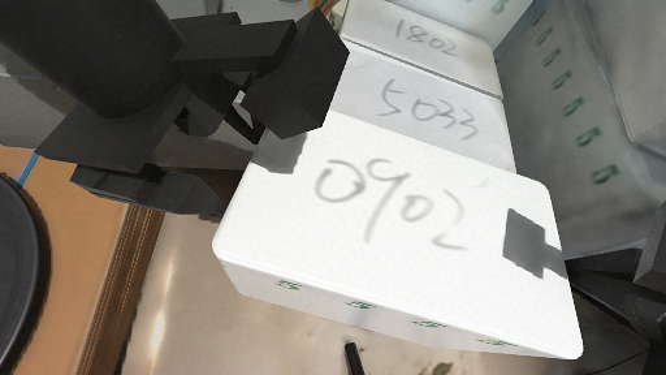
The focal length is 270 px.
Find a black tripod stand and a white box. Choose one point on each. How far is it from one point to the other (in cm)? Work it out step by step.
Black tripod stand: pixel (354, 361), depth ≈ 46.5 cm
White box: pixel (483, 272), depth ≈ 18.8 cm
Gap across the image ≈ 25.0 cm
Depth gap = 46.5 - 18.8 = 27.7 cm
Distance = sqrt(gap across the image^2 + depth gap^2) = sqrt(25.0^2 + 27.7^2) = 37.3 cm
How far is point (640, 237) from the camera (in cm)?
30.2
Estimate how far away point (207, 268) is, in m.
0.500
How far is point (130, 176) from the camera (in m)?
0.135
